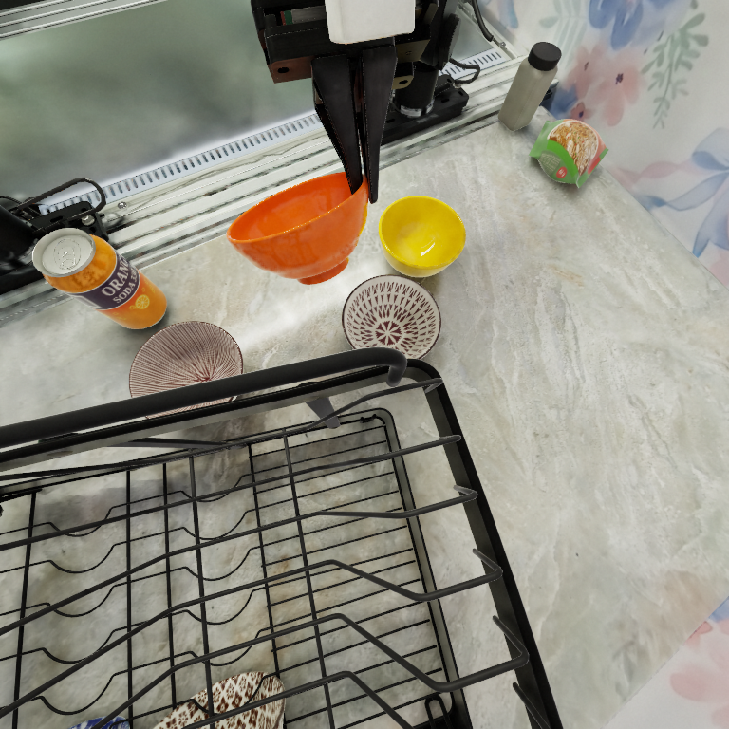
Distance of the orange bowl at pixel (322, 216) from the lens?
18.5 cm

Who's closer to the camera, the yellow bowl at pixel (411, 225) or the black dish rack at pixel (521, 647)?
the black dish rack

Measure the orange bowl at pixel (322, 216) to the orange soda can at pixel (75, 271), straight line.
25.3 cm

